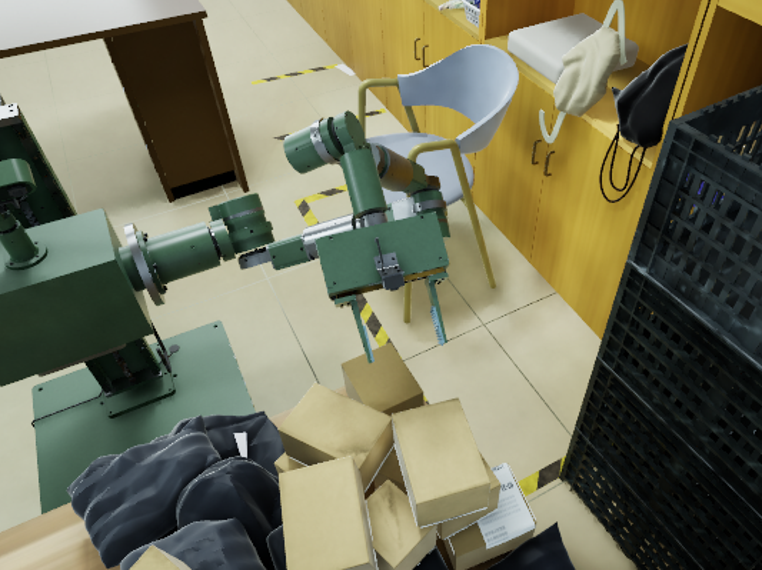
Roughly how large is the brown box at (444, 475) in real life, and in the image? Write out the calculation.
Actual span: about 14.0 cm
Edges: (426, 405), (456, 517)
Apparent span = sqrt((456 - 426)^2 + (517 - 405)^2) = 116 px
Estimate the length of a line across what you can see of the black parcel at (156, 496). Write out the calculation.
Actual span: about 12.6 cm
Edges: (129, 448), (174, 528)
Apparent span = sqrt((174 - 129)^2 + (528 - 448)^2) = 92 px
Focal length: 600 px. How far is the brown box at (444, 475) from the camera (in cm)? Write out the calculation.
Distance from the camera = focal length * actual span / apparent span = 600 * 14.0 / 116 = 72.4 cm
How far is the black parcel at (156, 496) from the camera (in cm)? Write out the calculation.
Distance from the camera = focal length * actual span / apparent span = 600 * 12.6 / 92 = 82.2 cm
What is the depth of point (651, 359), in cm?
128.3
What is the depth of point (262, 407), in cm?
187.6
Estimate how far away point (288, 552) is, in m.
0.671
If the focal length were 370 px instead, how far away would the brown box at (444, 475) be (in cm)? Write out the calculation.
Distance from the camera = focal length * actual span / apparent span = 370 * 14.0 / 116 = 44.7 cm
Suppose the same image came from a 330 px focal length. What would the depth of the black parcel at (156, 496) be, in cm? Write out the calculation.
Distance from the camera = focal length * actual span / apparent span = 330 * 12.6 / 92 = 45.2 cm
